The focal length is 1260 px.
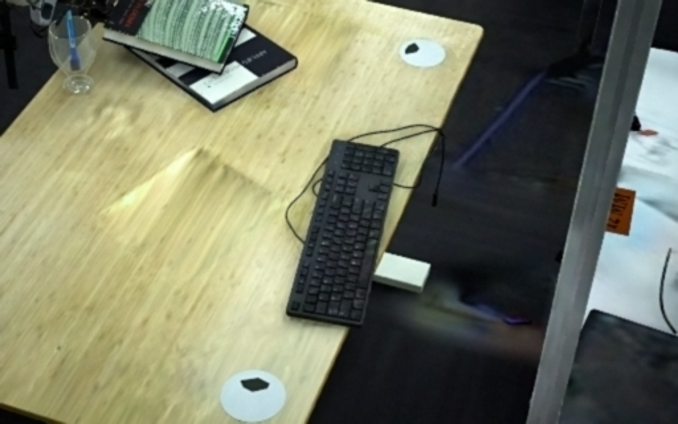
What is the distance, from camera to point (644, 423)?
188.3 centimetres

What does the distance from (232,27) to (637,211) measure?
86.4cm

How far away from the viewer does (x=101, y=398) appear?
6.211ft

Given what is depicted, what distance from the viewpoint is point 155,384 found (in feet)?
6.28

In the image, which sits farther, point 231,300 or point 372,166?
point 372,166

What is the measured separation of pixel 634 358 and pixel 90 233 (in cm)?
92.4

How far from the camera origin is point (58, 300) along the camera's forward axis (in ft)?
6.68

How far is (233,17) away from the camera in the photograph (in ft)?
8.24

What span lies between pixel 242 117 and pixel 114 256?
42.2 centimetres

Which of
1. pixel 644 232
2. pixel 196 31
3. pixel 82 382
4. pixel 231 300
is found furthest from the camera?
pixel 196 31

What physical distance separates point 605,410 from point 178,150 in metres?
0.91

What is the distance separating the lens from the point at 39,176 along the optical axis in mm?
2249

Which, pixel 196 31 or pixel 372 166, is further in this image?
pixel 196 31

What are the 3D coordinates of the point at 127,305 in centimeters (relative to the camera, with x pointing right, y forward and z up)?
(-34.1, 203.0, -15.1)

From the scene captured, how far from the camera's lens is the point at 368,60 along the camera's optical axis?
2.53 m

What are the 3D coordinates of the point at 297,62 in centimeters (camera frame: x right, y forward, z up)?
(-8.3, 249.5, 29.5)

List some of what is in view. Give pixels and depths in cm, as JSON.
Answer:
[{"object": "black keyboard", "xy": [363, 180], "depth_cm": 223.8}, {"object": "glass", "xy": [76, 68], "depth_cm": 236.6}]

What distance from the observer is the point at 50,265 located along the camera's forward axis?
6.858 ft
